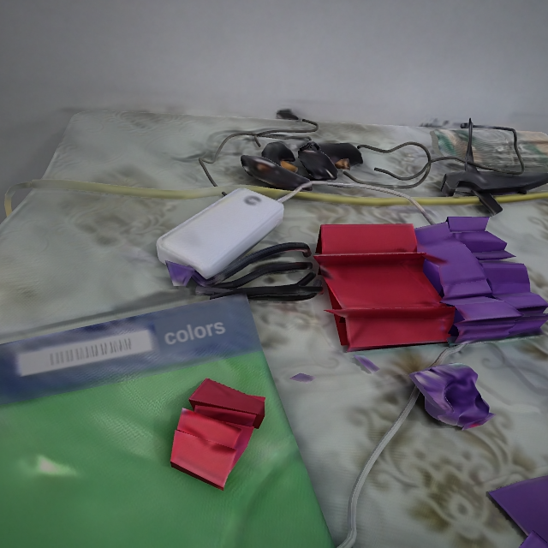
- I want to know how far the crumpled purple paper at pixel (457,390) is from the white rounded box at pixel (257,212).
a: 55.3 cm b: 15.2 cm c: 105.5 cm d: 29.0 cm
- d
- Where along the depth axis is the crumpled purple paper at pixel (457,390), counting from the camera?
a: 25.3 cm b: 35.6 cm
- b
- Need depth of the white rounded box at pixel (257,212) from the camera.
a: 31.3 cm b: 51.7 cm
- b
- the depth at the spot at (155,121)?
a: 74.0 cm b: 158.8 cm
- a
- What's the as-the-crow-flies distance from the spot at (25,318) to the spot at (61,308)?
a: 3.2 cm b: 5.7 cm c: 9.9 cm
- a
